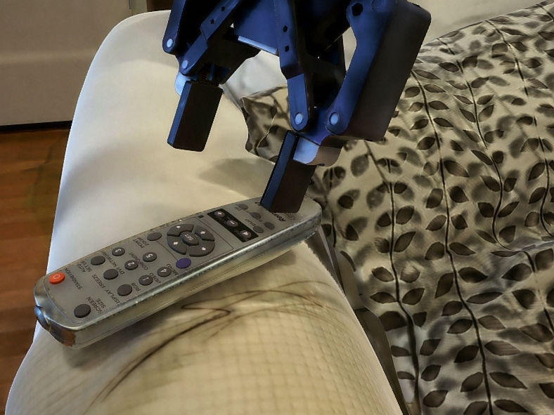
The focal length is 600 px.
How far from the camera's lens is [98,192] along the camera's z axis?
413 millimetres

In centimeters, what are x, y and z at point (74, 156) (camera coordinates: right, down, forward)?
(-16.7, -4.2, 49.5)

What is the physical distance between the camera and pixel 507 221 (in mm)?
466

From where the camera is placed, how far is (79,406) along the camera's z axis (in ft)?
0.858

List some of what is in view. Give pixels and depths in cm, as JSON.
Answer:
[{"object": "silver remote", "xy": [136, 291], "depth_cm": 28.1}]

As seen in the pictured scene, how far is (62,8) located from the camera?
1717mm

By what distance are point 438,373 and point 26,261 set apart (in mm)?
1173

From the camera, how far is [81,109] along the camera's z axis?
569 mm

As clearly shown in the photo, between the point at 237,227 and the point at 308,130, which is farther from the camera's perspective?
the point at 237,227

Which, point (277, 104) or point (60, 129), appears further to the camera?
point (60, 129)

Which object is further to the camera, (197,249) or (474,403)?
(474,403)

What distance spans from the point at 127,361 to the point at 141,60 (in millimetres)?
399

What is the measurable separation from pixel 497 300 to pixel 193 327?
23.0cm

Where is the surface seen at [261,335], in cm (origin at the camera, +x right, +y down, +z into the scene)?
(-0.8, 6.1, 29.0)

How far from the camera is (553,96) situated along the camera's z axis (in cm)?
48.2

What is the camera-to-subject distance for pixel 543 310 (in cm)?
40.6

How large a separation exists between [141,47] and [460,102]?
0.342 meters

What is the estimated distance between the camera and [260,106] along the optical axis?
39.9 centimetres
